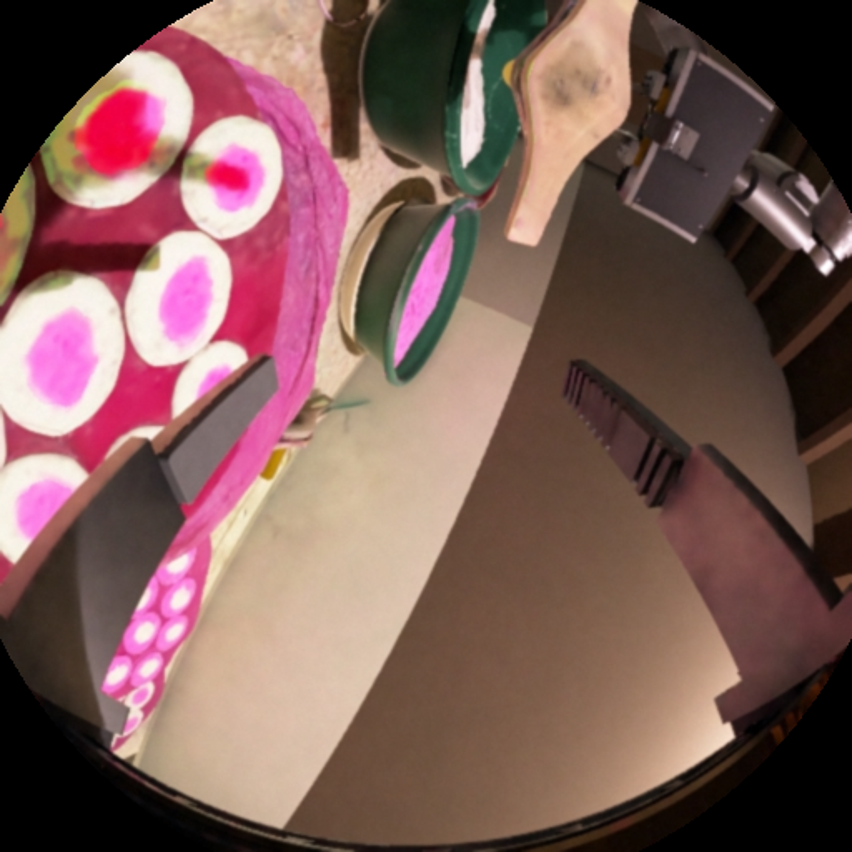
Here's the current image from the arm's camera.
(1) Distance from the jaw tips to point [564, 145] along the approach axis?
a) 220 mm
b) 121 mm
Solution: b
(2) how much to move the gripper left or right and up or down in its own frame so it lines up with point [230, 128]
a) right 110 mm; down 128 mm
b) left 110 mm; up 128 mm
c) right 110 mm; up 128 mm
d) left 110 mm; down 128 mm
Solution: b
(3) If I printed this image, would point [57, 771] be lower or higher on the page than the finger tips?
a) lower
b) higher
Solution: a
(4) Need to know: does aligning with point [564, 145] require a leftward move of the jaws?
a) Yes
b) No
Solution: b
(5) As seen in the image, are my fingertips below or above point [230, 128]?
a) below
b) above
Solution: a
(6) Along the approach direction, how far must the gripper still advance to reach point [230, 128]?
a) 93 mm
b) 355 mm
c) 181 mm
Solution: a
